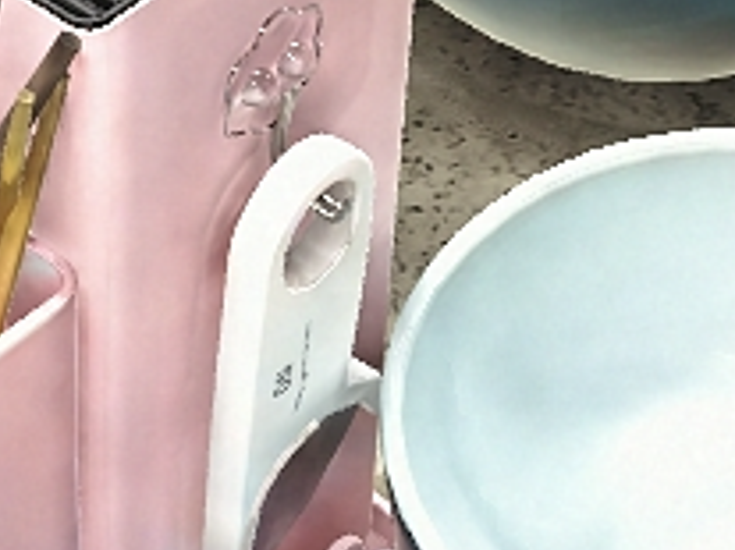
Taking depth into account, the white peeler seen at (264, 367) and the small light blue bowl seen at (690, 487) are 5.3 in apart.
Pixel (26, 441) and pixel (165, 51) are 3.3 in apart.
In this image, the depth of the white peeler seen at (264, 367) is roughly 23.3 in.
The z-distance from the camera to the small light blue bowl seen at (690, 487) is 26.9 in.
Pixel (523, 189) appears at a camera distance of 26.4 in.
